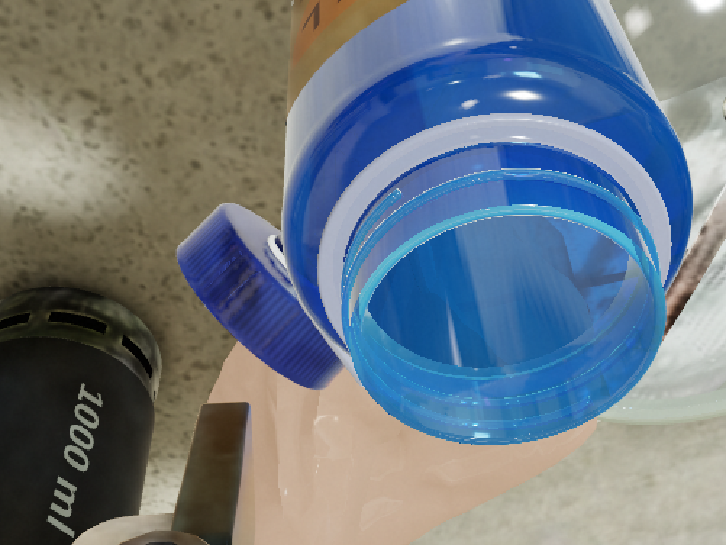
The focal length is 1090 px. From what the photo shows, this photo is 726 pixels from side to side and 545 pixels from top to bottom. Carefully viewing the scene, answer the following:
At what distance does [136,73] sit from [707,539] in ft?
1.17

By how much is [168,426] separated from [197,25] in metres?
0.25

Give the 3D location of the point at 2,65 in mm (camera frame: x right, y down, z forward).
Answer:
(-160, -91, 482)

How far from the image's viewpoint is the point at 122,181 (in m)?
0.52

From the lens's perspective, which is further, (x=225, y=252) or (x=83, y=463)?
(x=83, y=463)

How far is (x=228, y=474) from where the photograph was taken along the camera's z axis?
0.437ft

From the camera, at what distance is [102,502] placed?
0.47 m

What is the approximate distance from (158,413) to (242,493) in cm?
49.4

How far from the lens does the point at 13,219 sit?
53.3 cm

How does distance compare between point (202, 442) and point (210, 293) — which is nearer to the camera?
point (202, 442)

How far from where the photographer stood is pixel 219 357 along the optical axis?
1.942ft

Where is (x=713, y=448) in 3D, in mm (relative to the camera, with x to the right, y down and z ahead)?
(187, 94, 582)

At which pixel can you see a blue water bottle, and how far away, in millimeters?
[484,215], 199 millimeters

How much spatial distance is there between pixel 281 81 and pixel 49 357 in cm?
16.9

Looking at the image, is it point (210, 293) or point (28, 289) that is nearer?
point (210, 293)

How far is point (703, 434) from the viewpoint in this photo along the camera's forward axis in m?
0.59

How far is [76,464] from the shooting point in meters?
0.47

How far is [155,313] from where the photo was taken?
572 millimetres
